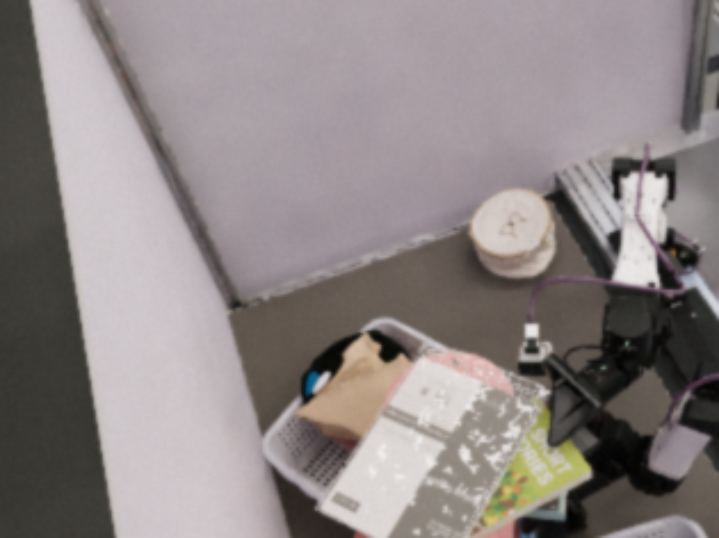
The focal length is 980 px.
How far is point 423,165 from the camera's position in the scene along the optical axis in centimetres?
195.3

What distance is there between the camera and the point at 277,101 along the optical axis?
1.738 m

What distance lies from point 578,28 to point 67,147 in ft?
3.728

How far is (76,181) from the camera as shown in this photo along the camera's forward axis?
96.6 centimetres

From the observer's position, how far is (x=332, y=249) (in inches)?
80.61

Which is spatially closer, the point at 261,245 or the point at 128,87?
the point at 128,87

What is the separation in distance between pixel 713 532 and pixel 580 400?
18.23 inches

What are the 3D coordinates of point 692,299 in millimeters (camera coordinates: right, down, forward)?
(618, 57, 1800)

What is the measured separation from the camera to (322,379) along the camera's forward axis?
169.2 centimetres

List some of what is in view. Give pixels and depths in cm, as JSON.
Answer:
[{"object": "green book", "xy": [555, 468], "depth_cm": 122.7}, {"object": "black cloth", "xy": [329, 365], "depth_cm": 171.7}, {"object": "cream bag", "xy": [521, 245], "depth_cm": 185.0}]

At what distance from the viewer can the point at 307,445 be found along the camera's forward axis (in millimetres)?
1731

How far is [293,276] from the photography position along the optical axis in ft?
6.797

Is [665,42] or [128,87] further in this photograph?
[665,42]

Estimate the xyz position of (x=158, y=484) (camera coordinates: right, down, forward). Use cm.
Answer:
(-17.2, 18.5, 83.2)

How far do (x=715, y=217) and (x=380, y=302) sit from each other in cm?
67.9

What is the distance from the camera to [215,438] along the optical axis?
1246 millimetres

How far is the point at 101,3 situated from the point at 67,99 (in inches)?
17.22

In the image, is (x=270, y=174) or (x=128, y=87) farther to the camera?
(x=270, y=174)
